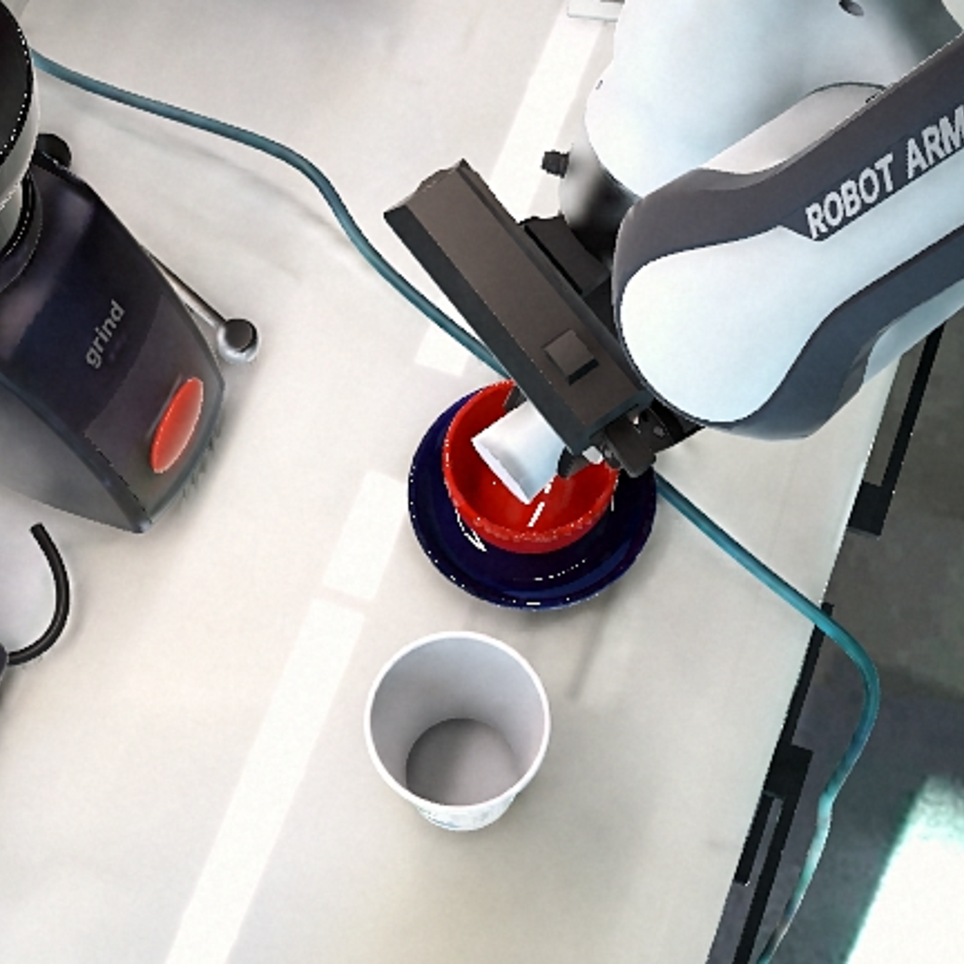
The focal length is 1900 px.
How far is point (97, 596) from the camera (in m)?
1.060
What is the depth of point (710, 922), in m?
0.970
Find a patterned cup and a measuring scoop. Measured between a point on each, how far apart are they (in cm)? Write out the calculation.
Patterned cup: pixel (460, 737), depth ~ 100.8 cm
Measuring scoop: pixel (237, 333), depth ~ 109.7 cm
Gap in the image plane ~ 25.3 cm
Depth gap = 109.7 - 100.8 = 8.9 cm
Straight-line distance = sqrt(gap in the image plane**2 + depth gap**2) = sqrt(25.3**2 + 8.9**2) = 26.8 cm
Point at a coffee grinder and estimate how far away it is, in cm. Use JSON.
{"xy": [52, 344], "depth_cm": 93.1}
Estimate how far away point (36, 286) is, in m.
0.921
